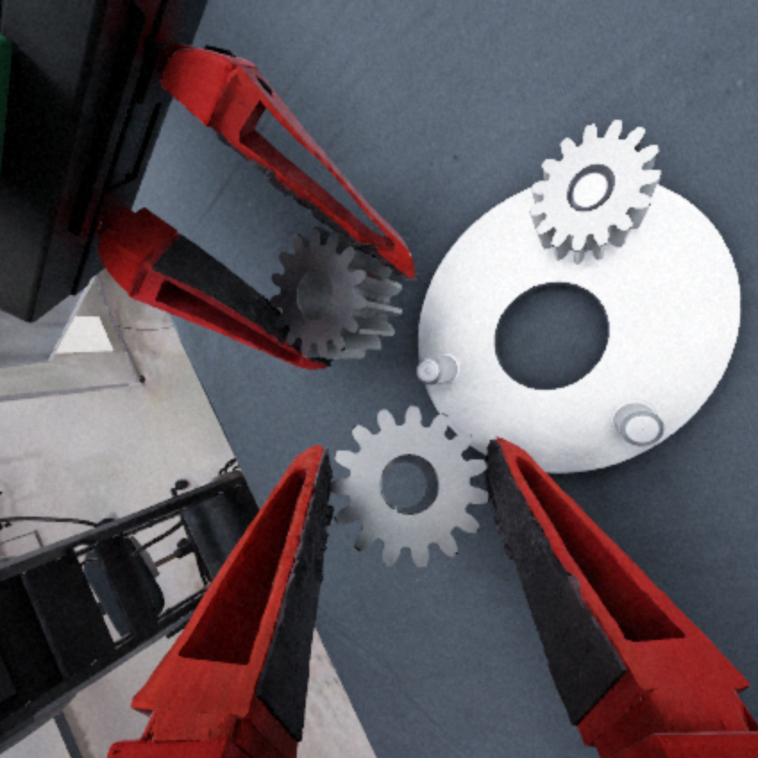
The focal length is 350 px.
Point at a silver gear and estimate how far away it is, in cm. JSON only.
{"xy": [367, 483], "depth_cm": 9.0}
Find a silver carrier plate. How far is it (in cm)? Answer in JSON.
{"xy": [689, 331], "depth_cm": 14.3}
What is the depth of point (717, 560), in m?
0.160
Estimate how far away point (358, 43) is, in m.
0.192
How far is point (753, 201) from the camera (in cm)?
13.3
